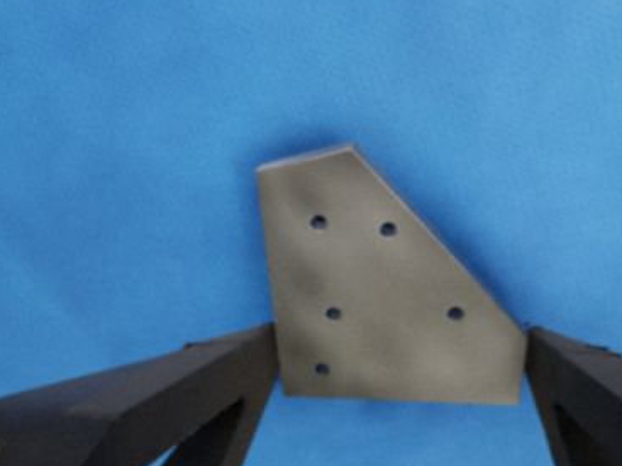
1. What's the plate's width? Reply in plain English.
Best guess: 2 inches.
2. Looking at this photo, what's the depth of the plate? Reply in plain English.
Around 6 inches.
